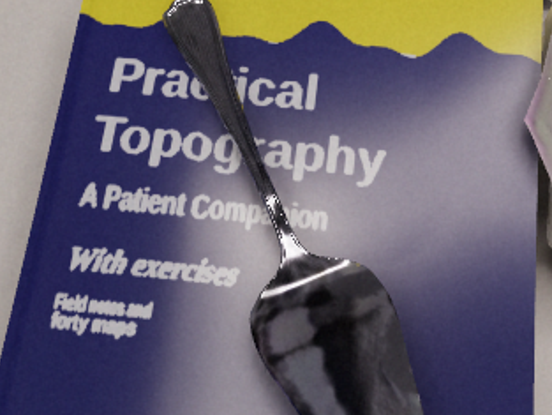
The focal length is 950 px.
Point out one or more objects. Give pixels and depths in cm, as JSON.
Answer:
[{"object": "metal utensil", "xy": [314, 352], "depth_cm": 31.9}]

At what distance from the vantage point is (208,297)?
338 millimetres

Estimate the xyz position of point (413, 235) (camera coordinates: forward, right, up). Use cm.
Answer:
(34.2, 5.0, -1.0)

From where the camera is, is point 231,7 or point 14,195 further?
point 14,195

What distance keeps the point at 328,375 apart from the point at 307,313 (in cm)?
2.4

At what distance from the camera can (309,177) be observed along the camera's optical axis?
0.352 meters

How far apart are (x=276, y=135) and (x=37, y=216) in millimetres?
93

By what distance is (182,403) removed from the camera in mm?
325

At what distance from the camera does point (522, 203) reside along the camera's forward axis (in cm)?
34.4

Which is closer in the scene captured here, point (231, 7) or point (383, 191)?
point (383, 191)

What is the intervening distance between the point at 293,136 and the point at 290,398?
100 mm

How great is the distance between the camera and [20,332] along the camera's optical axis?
33.8cm

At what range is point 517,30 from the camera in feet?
1.202

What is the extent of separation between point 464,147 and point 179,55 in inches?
4.58

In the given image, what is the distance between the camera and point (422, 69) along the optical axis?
365 millimetres

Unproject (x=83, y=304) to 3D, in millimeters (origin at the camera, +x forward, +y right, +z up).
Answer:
(339, -68, -34)

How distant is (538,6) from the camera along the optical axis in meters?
0.369
